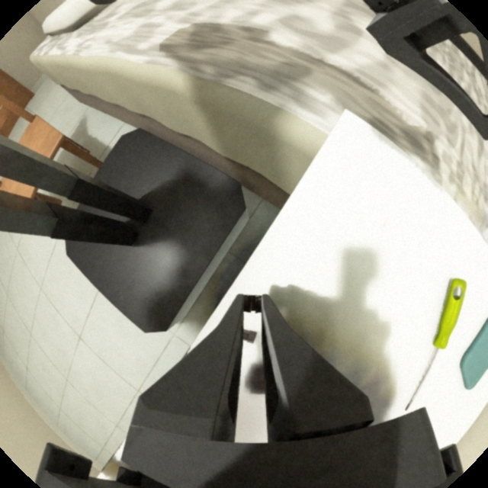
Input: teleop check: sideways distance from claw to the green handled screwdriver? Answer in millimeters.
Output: Right by 183mm.
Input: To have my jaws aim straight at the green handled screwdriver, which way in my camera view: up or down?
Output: Down.
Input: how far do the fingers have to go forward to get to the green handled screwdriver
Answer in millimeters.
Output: 5mm.
